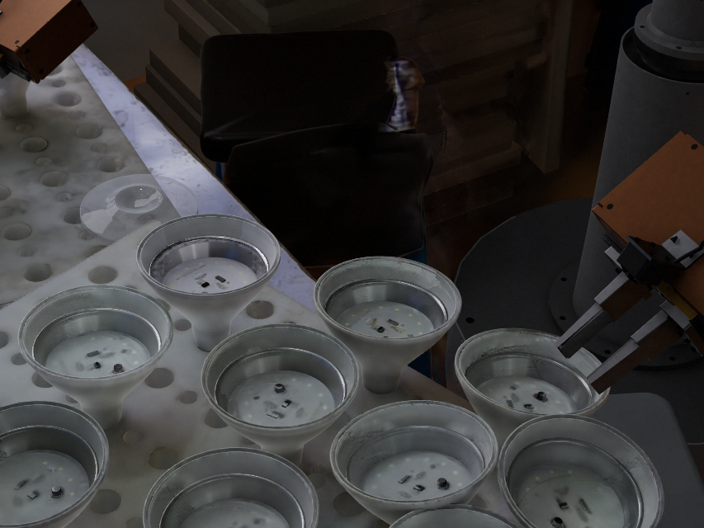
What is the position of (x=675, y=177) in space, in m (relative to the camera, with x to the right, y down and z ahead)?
(0.217, -0.058, 1.010)

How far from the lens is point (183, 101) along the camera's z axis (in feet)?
8.622

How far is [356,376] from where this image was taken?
3.710 ft

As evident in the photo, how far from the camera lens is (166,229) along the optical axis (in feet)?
4.181

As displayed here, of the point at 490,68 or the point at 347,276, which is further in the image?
the point at 490,68

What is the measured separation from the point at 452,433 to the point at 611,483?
12.0 centimetres

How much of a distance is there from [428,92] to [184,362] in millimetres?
1440

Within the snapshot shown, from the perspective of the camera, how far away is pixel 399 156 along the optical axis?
82.76 inches

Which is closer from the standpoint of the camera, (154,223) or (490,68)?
(154,223)

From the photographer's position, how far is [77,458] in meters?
1.091

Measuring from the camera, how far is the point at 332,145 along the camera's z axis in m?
2.078

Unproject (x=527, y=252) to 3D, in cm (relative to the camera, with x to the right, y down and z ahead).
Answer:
(25.9, -1.8, 221.7)

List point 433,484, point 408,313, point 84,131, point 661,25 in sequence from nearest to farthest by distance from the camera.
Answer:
point 433,484 → point 408,313 → point 84,131 → point 661,25

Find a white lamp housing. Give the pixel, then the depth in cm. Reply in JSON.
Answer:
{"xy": [186, 263], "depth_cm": 128.5}

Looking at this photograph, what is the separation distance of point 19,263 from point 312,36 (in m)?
0.965

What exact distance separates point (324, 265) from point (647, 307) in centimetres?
47.6

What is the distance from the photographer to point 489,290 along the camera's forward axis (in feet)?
7.032

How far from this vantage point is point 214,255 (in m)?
1.293
